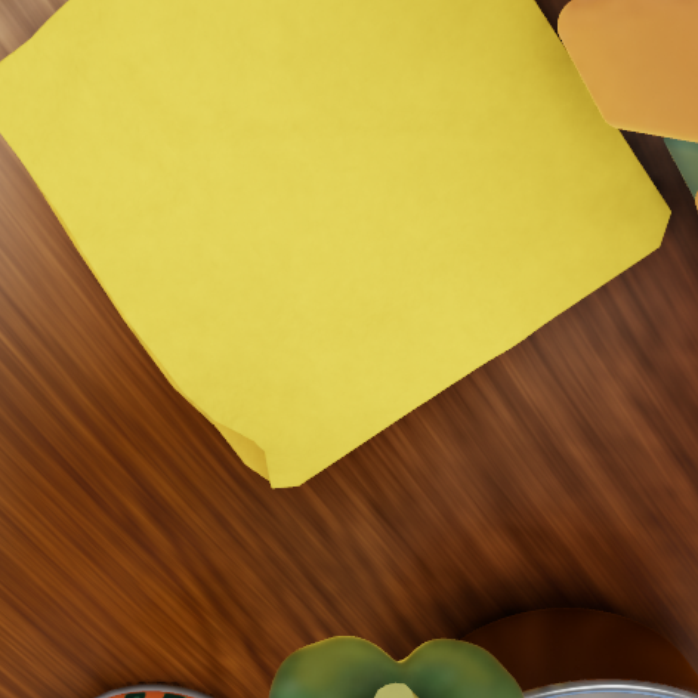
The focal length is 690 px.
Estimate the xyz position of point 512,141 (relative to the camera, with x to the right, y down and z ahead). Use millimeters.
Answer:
(33, -42, 142)

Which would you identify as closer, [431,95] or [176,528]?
[431,95]

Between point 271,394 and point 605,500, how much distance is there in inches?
3.63

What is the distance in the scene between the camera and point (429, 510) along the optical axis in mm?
182

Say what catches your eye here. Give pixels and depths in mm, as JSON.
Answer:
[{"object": "yellow cloth", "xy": [250, 127], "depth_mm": 141}]

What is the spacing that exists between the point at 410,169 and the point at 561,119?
0.032 meters

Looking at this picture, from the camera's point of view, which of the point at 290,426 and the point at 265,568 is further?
the point at 265,568

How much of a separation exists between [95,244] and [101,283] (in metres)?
0.011

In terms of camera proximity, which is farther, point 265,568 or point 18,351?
point 265,568

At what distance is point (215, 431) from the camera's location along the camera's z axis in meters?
0.174

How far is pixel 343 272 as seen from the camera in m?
0.153

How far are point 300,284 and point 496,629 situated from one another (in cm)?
10.9

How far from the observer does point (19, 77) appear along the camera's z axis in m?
0.139

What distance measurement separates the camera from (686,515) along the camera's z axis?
0.597ft

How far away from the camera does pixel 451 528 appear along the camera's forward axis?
0.603 feet

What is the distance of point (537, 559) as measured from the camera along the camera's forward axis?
0.615 feet

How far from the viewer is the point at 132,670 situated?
202mm

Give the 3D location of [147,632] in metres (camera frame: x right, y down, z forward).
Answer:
(-0.058, 0.081, 0.197)
